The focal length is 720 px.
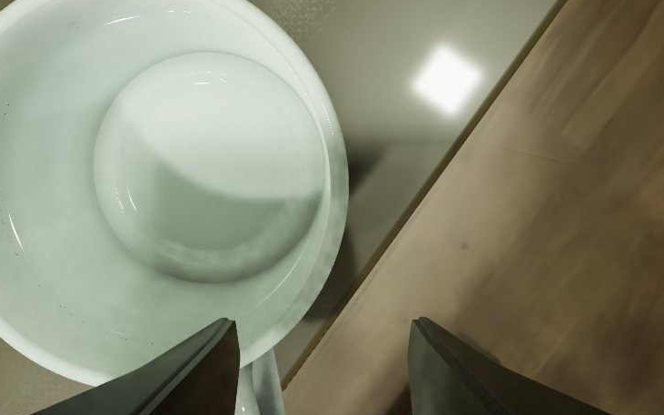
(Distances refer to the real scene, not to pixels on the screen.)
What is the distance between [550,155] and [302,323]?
3.129 feet

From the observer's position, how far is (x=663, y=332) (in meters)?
1.127

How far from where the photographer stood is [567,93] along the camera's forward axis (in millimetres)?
1096

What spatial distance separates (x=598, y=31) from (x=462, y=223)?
13.79 inches

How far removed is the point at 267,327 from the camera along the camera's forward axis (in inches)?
6.13

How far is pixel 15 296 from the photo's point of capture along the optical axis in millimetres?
167

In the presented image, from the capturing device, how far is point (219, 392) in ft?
0.355

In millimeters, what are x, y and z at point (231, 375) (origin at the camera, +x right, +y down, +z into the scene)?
(-17, 28, 120)

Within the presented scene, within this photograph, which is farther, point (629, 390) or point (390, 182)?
point (629, 390)

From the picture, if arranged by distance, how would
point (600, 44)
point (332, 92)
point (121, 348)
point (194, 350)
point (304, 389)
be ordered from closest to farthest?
point (194, 350) → point (121, 348) → point (332, 92) → point (600, 44) → point (304, 389)

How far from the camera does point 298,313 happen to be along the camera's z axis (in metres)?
0.152

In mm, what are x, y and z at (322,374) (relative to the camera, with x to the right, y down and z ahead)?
(-15, 272, 1180)

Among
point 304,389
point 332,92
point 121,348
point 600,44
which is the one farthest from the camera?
point 304,389

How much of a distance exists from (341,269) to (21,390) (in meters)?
0.113

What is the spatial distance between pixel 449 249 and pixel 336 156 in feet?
3.317

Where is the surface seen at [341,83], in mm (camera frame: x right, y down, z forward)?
(3, -37, 217)

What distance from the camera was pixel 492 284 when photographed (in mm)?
1140

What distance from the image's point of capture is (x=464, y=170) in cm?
112.3

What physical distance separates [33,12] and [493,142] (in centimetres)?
101.3

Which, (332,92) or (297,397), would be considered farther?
(297,397)

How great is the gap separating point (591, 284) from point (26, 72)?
3.543 feet

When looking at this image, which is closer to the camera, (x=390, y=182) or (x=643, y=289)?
(x=390, y=182)

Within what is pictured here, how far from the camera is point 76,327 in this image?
17.3cm
